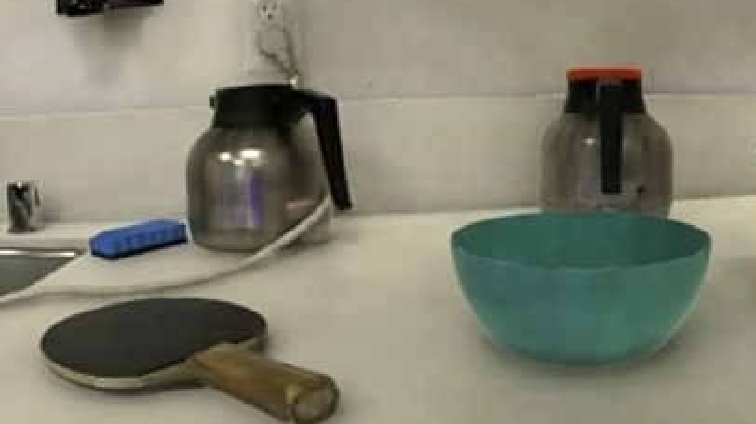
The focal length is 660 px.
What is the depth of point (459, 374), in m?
0.372
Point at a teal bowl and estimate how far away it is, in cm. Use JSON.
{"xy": [514, 272], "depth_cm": 35.6}
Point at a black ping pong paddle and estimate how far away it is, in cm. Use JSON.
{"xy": [149, 328], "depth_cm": 40.2}
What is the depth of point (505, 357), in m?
0.395
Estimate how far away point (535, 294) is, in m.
0.353
